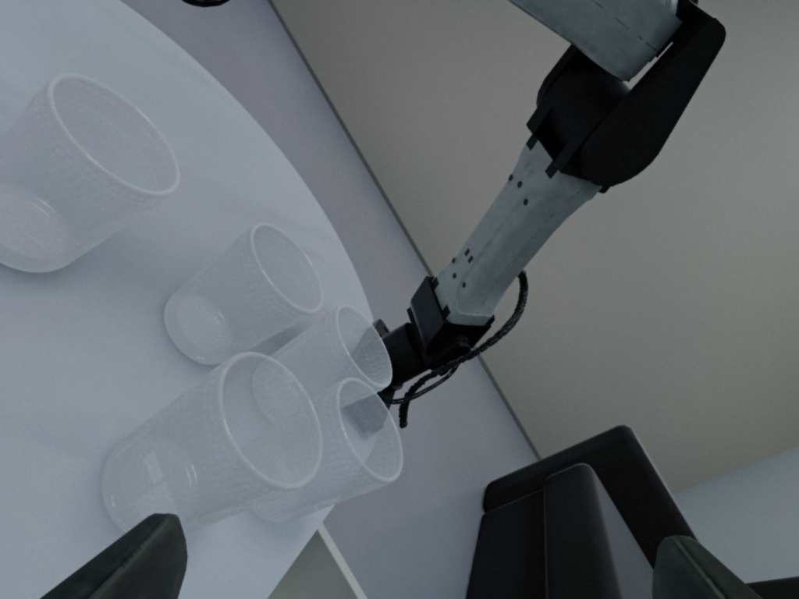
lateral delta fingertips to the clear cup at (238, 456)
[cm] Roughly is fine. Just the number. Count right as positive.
-8
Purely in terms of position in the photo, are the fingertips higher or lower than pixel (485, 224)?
lower
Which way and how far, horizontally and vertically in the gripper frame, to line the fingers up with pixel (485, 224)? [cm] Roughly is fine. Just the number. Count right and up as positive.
+6, -7
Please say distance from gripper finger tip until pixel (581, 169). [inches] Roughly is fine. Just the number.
14
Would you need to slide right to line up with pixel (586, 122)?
yes
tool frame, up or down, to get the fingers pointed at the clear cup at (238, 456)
down
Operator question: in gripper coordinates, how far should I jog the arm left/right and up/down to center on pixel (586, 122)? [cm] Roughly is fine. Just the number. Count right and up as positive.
+12, +3
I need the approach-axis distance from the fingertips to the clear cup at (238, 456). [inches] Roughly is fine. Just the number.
4
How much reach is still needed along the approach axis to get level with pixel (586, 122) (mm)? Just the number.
331
